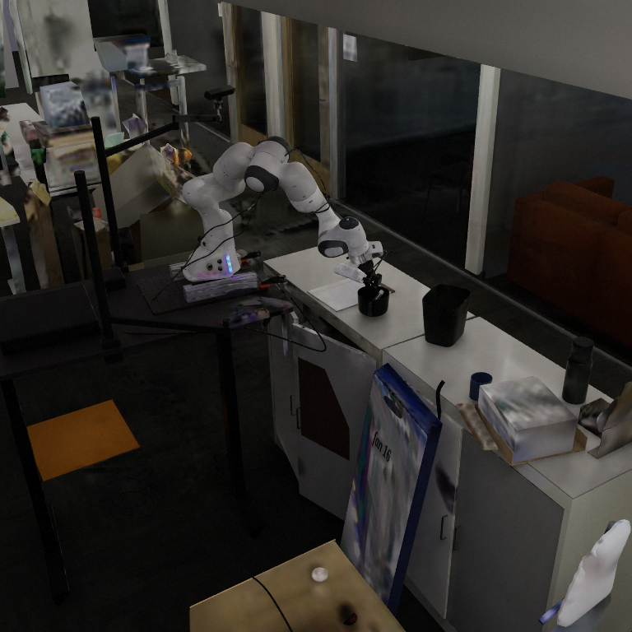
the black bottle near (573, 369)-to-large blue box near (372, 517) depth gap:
37 centimeters
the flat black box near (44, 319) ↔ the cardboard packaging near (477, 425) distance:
154 centimeters
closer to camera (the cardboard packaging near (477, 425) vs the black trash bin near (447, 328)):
The cardboard packaging
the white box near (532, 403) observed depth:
226 centimeters
